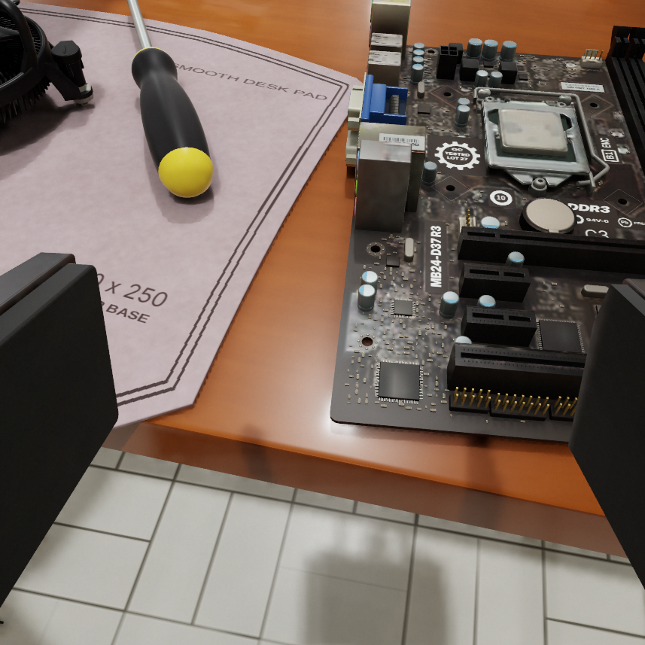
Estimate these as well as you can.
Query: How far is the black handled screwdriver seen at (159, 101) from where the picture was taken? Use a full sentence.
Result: By my estimate, the black handled screwdriver seen at (159, 101) is 25.7 centimetres from the camera.
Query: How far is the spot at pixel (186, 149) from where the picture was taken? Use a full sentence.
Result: By my estimate, the spot at pixel (186, 149) is 23.8 centimetres from the camera.
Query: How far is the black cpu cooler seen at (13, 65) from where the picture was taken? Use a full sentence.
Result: By my estimate, the black cpu cooler seen at (13, 65) is 26.8 centimetres from the camera.
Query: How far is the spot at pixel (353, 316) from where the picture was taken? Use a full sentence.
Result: By my estimate, the spot at pixel (353, 316) is 21.3 centimetres from the camera.
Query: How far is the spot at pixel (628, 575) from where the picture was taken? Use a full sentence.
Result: By my estimate, the spot at pixel (628, 575) is 86.7 centimetres from the camera.
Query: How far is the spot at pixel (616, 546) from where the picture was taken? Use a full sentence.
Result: By my estimate, the spot at pixel (616, 546) is 18.6 centimetres from the camera.
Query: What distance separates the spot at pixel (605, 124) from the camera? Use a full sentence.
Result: The spot at pixel (605, 124) appears at a camera distance of 28.7 centimetres.
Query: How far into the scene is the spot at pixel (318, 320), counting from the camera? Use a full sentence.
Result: The camera sees the spot at pixel (318, 320) at a depth of 21.8 centimetres.
